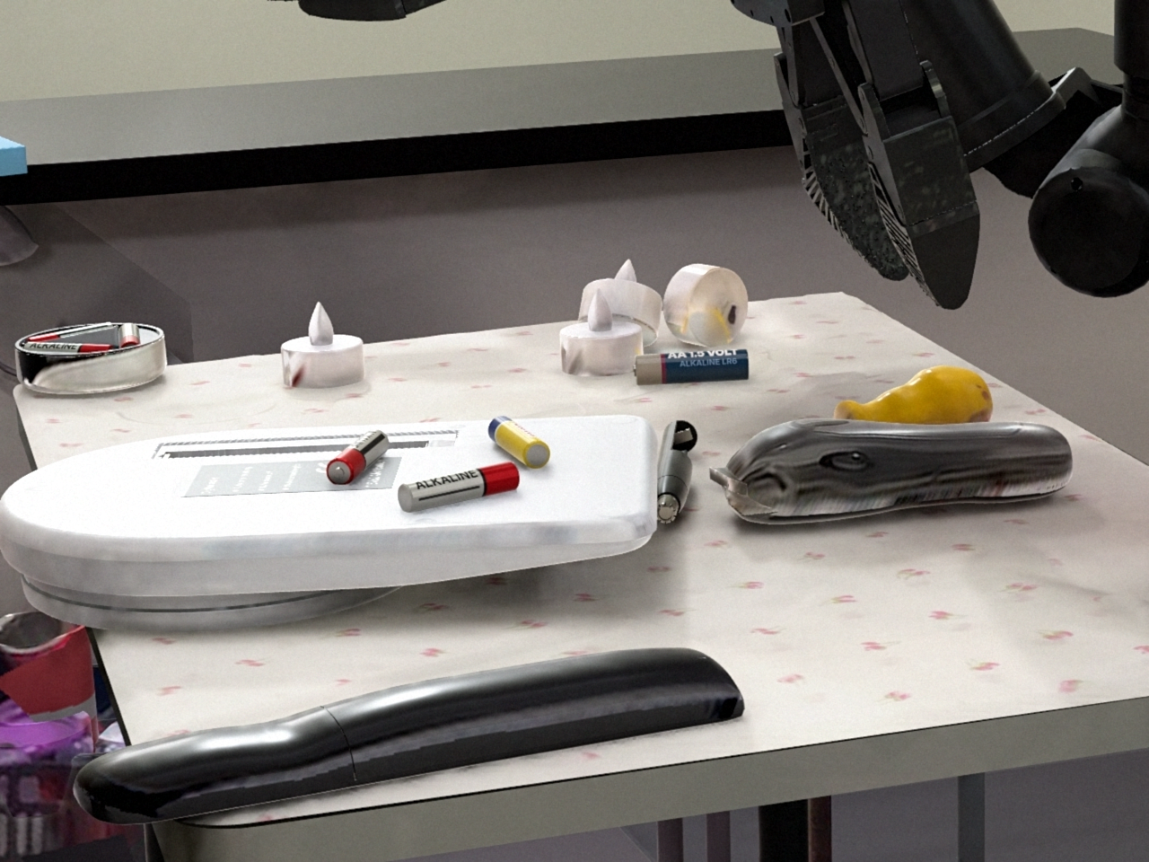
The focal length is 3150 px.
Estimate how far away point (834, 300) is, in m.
1.534
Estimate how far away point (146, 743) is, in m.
0.907
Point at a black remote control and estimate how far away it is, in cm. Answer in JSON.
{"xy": [305, 744], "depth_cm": 89.8}
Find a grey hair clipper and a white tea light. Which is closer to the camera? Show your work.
Grey hair clipper: at (867, 465), depth ≈ 113.1 cm
White tea light: at (308, 367), depth ≈ 139.7 cm
Depths: 113.1 < 139.7
Closer to the camera: grey hair clipper
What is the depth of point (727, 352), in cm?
137.3
